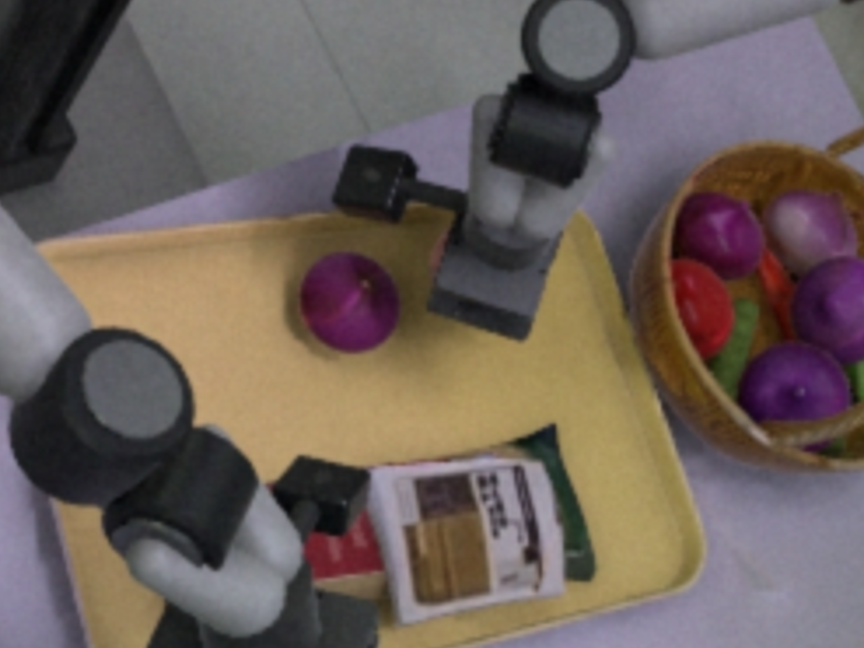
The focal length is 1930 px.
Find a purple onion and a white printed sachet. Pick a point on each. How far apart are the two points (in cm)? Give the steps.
Purple onion: at (362, 316), depth ≈ 125.7 cm
White printed sachet: at (470, 558), depth ≈ 124.4 cm
Offset in the image plane ≈ 17.1 cm
Depth offset = 125.7 − 124.4 = 1.3 cm
Total distance = √(offset in the image plane² + depth offset²) = √(17.1² + 1.3²) = 17.1 cm
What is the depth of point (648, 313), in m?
1.370
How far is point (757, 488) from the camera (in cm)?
142.6
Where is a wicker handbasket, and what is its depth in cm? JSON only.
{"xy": [753, 176], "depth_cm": 148.3}
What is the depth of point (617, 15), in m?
1.070
